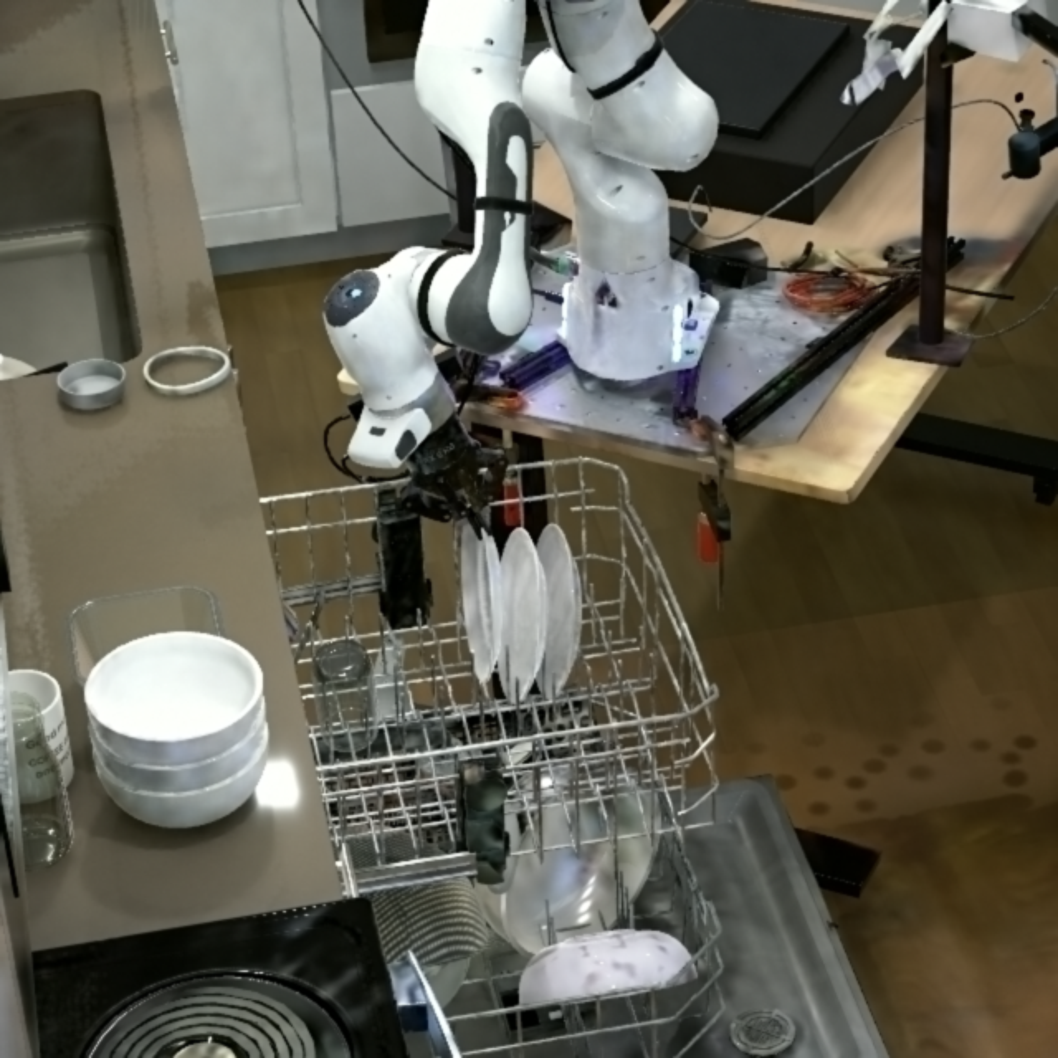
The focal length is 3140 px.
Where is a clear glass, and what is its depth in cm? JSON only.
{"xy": [347, 693], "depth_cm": 340.8}
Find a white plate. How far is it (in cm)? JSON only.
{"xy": [486, 562], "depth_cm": 354.1}
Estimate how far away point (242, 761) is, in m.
2.875
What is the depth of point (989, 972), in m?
4.036
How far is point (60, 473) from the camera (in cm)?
343.2
